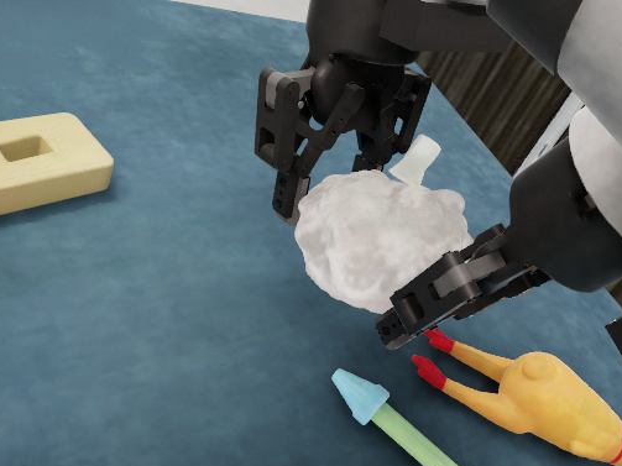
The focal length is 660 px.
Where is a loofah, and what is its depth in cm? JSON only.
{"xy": [367, 249], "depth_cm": 38.9}
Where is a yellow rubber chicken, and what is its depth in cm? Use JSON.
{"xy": [537, 386], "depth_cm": 53.8}
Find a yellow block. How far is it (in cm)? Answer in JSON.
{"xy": [55, 172], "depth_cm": 51.4}
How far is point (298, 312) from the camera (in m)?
0.562
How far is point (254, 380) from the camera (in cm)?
49.3
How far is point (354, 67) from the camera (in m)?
0.416
